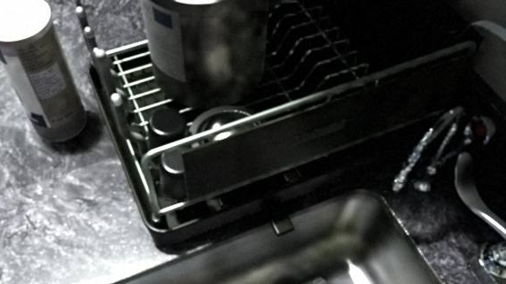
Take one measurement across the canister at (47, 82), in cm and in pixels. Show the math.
True size ≈ 7.1 cm
Opposite edges: (16, 94), (71, 74)
Size in the image = √((71 − 16)² + (94 − 74)²) = 59 px
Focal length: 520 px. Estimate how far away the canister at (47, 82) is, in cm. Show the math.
Depth = focal length × true size / size in the image = 520 × 7.1 / 59 = 62.6 cm
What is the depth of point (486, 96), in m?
0.620
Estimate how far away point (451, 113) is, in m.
0.512
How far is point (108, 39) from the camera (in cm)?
82.5
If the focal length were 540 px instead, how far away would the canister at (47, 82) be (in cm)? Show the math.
Depth = focal length × true size / size in the image = 540 × 7.1 / 59 = 65.0 cm
